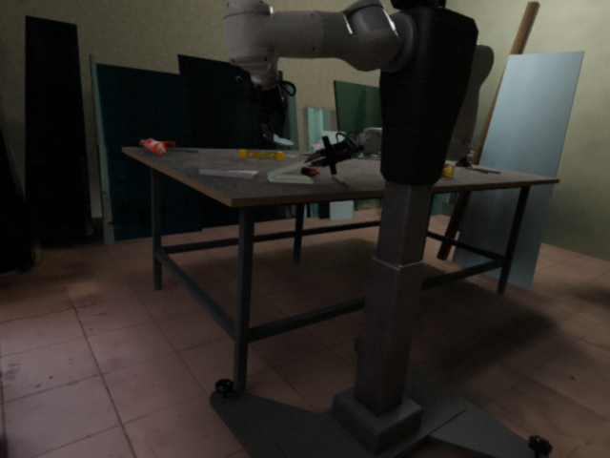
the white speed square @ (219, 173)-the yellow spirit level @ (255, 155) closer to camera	The white speed square
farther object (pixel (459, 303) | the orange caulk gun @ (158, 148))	Pixel (459, 303)
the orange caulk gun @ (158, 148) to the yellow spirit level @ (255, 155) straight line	0.48 m
